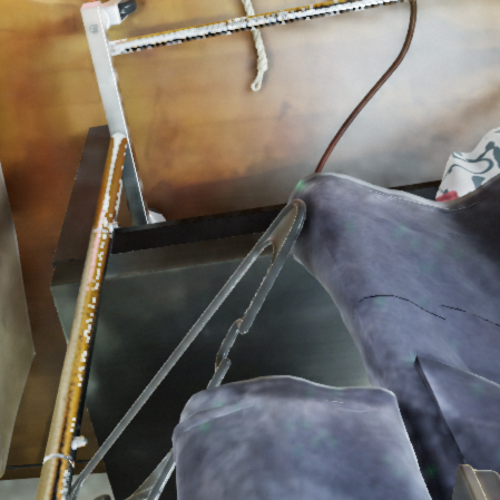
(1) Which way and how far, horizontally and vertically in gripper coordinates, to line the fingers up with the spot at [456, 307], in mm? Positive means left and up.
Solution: -149, -130
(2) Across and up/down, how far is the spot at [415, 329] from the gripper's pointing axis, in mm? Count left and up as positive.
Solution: -117, -124
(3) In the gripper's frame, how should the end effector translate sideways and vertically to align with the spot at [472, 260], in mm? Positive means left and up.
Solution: -181, -133
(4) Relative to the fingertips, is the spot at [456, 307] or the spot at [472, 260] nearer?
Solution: spot at [456, 307]
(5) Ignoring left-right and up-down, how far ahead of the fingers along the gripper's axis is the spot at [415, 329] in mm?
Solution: 266
